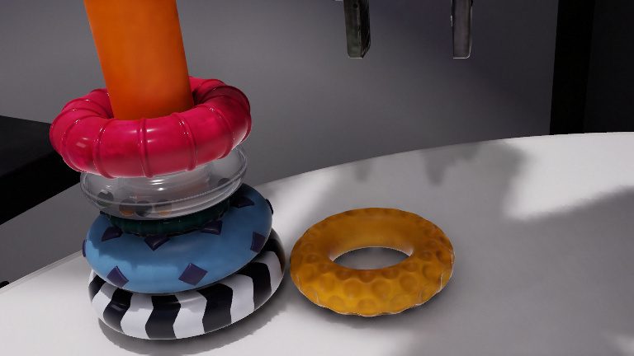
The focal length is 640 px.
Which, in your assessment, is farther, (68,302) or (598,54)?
(598,54)

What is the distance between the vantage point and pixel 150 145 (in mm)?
271

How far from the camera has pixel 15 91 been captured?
1.449m

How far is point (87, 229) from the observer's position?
162.1 centimetres

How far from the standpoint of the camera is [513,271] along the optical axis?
1.118 ft

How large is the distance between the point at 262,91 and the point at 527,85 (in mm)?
715

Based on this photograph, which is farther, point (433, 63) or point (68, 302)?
point (433, 63)

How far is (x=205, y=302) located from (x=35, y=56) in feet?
4.289

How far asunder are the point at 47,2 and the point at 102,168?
1274 millimetres

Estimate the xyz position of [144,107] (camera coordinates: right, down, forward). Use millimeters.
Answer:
(-78, -32, 289)

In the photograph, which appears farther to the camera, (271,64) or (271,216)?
(271,64)

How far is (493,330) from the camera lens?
0.300 meters

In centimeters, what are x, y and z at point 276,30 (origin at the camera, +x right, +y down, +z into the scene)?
(-9.7, -34.9, 151.5)

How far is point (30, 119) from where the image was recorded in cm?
148.1

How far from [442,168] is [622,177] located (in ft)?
0.388

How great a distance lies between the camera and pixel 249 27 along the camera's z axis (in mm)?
1499

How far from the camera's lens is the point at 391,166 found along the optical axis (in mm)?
474
